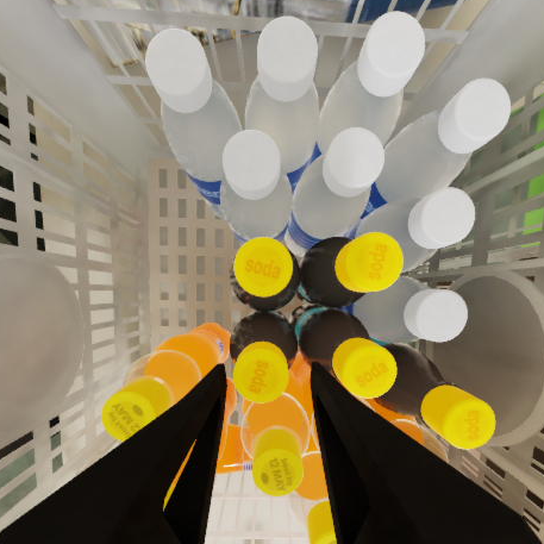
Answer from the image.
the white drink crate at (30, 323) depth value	14.3cm
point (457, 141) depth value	13.7cm
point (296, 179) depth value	21.1cm
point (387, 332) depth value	14.7cm
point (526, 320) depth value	11.6cm
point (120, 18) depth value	17.0cm
